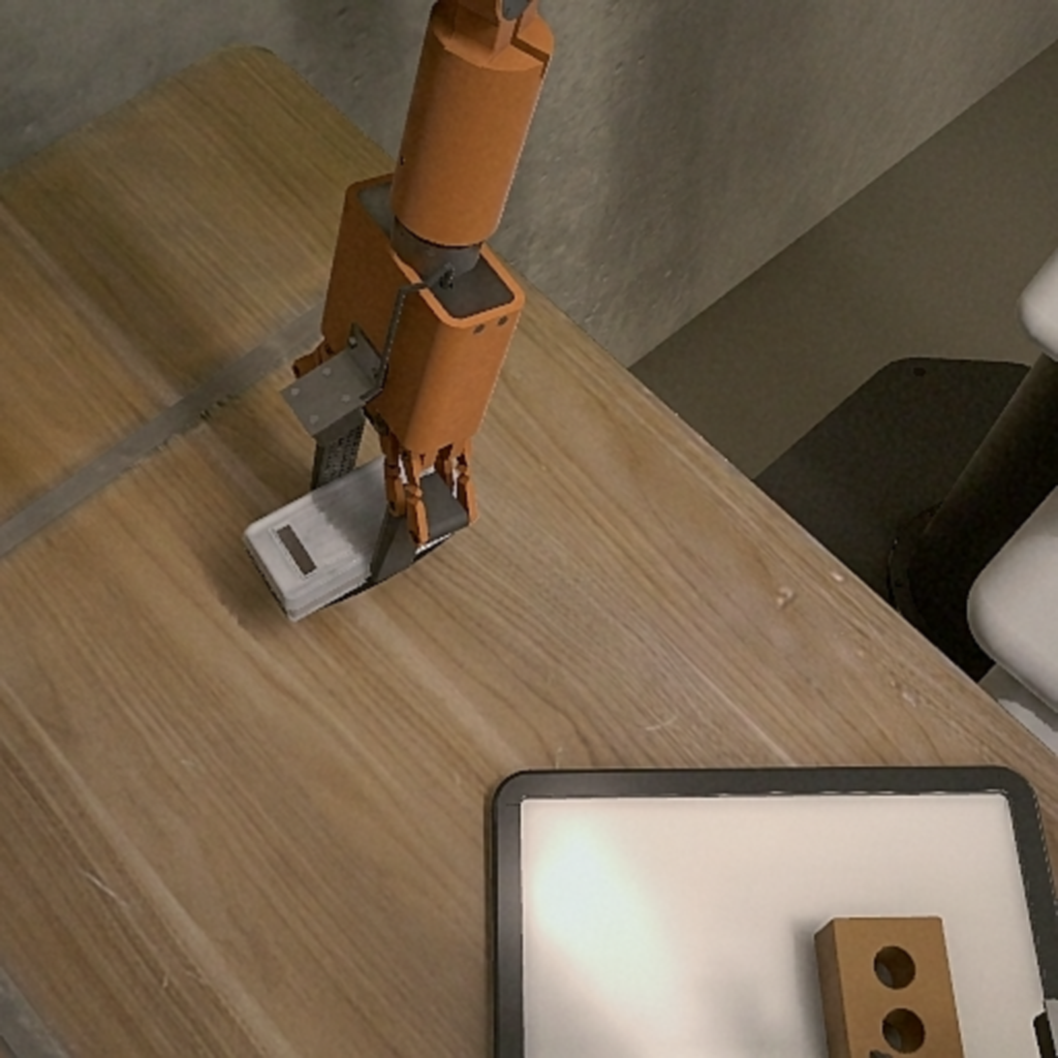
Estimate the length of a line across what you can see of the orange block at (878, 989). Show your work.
Physical span ~ 6.2 cm
Edges: (820, 996), (952, 981)
Apparent span = sqrt((952 - 820)**2 + (996 - 981)**2) = 133 px
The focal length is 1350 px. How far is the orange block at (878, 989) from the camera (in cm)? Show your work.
Depth = focal length * physical span / apparent span = 1350 * 6.2 / 133 = 62.9 cm
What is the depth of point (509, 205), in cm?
134.8
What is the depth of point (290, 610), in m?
0.67
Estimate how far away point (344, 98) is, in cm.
105.9
